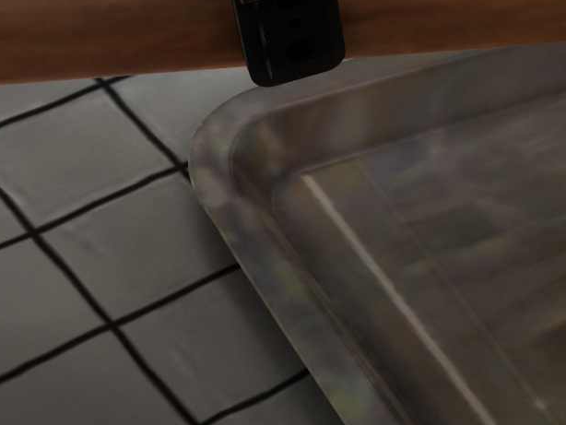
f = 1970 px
The wooden rolling pin at pixel x=374, y=1 closer than 20 cm to the lens? (yes/no) -> No.
I want to know how far the spot at x=223, y=134 is from the camera. -> 52 cm.
What is the depth value of the spot at x=489, y=408? -> 48 cm.
